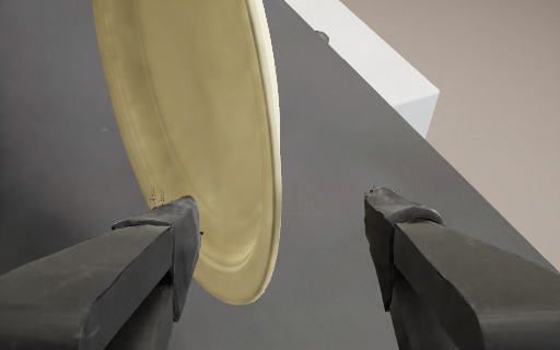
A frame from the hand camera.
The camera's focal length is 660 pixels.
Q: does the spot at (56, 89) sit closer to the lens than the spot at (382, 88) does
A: yes
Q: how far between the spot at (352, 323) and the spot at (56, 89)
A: 25.0 cm
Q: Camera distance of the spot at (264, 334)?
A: 31.4 cm
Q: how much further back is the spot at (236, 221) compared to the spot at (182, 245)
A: 9.7 cm
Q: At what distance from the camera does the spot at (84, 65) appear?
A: 45.7 cm
